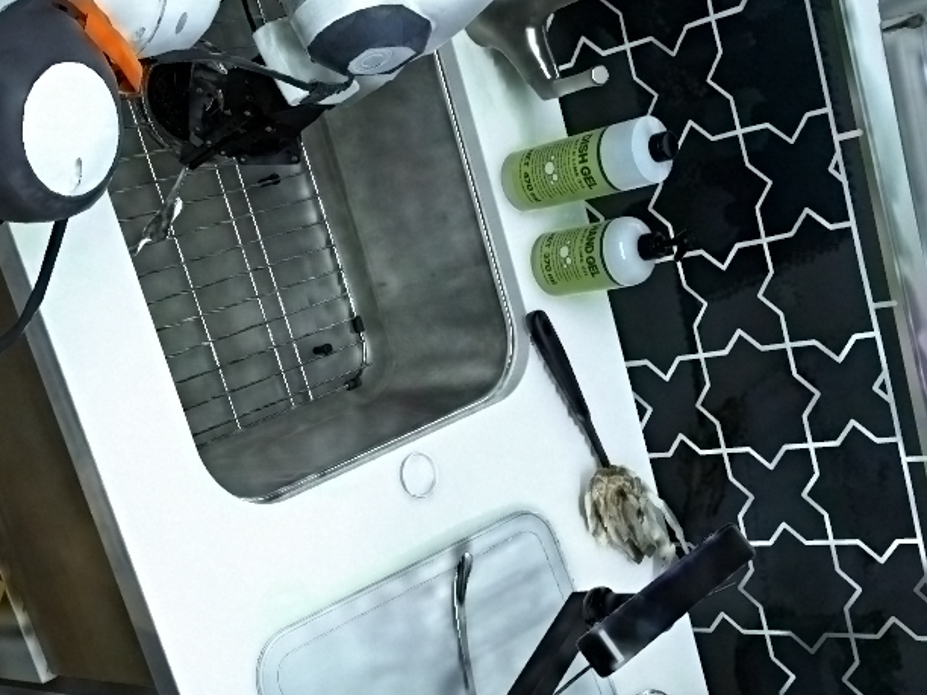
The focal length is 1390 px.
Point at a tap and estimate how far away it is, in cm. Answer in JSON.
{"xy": [515, 18], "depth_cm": 132.8}
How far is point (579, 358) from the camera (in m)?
1.481
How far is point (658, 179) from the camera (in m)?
1.306
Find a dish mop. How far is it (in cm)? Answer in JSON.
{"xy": [623, 498], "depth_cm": 148.6}
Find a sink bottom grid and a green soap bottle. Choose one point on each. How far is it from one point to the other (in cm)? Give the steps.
Sink bottom grid: pixel (350, 385), depth ≈ 152.9 cm
Green soap bottle: pixel (553, 183), depth ≈ 135.4 cm
Offset across the image ≈ 28.4 cm
Depth offset = 152.9 - 135.4 = 17.5 cm
Total distance = √(offset across the image² + depth offset²) = √(28.4² + 17.5²) = 33.4 cm
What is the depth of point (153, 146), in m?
1.392
